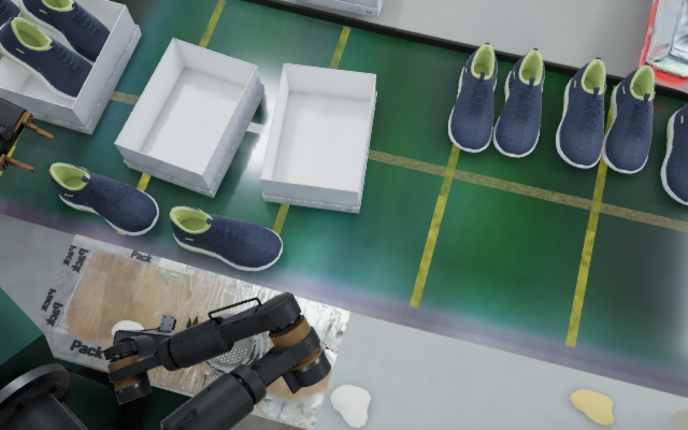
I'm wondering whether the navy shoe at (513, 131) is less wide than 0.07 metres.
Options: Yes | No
No
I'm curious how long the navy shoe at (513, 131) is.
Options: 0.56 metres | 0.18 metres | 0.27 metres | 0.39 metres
0.27 metres
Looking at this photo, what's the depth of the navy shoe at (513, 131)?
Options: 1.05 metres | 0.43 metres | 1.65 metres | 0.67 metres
1.65 metres
